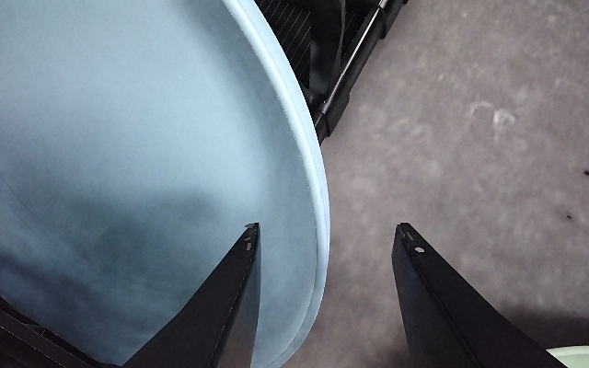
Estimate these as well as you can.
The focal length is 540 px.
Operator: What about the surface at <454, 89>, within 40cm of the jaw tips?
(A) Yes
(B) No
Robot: A
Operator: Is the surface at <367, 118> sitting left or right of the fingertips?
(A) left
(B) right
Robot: B
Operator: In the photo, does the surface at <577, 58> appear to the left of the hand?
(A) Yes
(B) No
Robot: B
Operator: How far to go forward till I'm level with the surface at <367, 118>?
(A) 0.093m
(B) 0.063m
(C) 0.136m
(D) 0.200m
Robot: C
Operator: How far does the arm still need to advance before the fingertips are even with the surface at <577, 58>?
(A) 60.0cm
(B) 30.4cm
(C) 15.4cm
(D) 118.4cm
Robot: C
